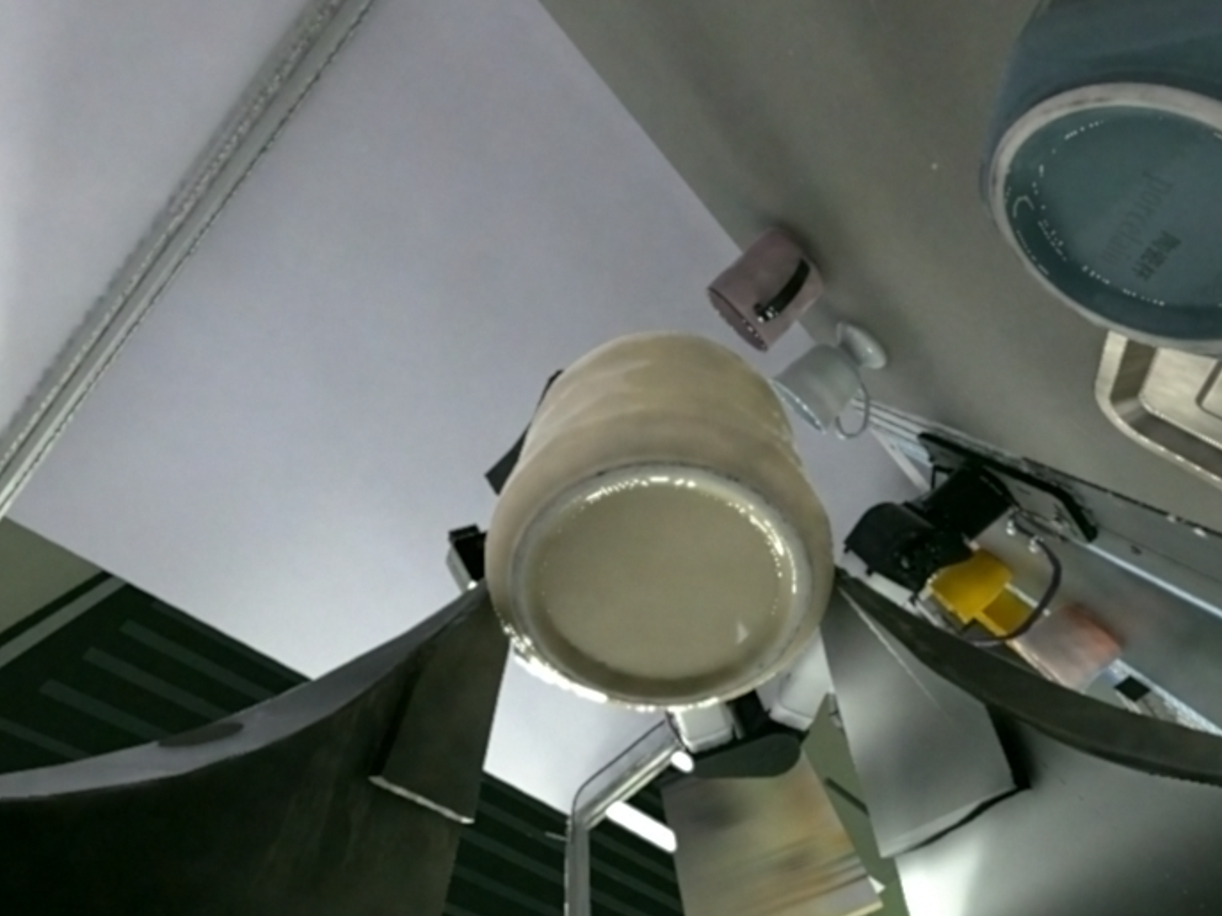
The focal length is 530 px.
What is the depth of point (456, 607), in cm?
11.6
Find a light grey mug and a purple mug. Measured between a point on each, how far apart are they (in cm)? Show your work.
Light grey mug: at (815, 401), depth ~ 53.7 cm
Purple mug: at (751, 292), depth ~ 48.8 cm
Gap in the image plane ~ 11.8 cm
Depth gap = 53.7 - 48.8 = 4.9 cm
Distance = sqrt(gap in the image plane**2 + depth gap**2) = sqrt(11.8**2 + 4.9**2) = 12.8 cm
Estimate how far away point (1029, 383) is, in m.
0.370
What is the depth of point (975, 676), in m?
0.078
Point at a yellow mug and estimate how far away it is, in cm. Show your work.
Location: (957, 589)
Opposite edges: (946, 606), (995, 556)
Span in pixels = sqrt((995 - 946)**2 + (606 - 556)**2) = 70 px
True span ~ 11.0 cm
Distance from the camera = focal length * true span / span in pixels = 530 * 11.0 / 70 = 83.3 cm
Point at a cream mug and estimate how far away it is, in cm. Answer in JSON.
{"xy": [687, 598], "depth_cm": 12.3}
